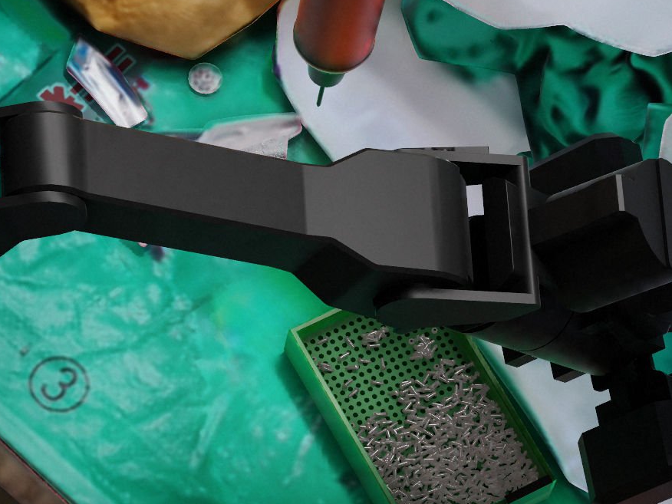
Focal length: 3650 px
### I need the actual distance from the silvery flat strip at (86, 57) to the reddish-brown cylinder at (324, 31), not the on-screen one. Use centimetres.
23

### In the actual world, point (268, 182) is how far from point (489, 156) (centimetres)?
12

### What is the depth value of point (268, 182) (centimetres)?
163

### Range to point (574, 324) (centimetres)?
174

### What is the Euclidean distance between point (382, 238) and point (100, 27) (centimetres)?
34

